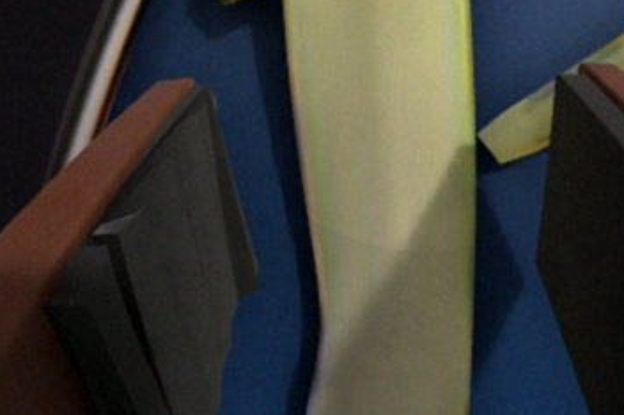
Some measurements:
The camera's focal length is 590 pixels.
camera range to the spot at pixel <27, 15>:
7 cm
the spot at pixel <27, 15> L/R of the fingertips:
left
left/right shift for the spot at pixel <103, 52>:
4 cm to the left
